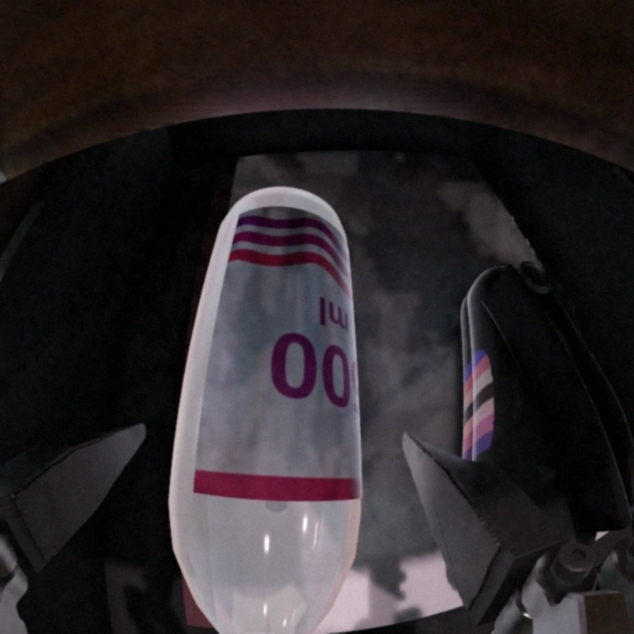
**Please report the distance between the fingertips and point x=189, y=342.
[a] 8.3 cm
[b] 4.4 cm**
a

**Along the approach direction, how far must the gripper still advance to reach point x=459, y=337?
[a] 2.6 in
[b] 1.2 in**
a

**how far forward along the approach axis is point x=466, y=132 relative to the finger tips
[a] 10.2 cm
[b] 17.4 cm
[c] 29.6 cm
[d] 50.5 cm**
b

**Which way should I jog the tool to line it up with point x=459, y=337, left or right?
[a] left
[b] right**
b

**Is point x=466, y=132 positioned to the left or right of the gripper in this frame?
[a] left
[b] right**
b

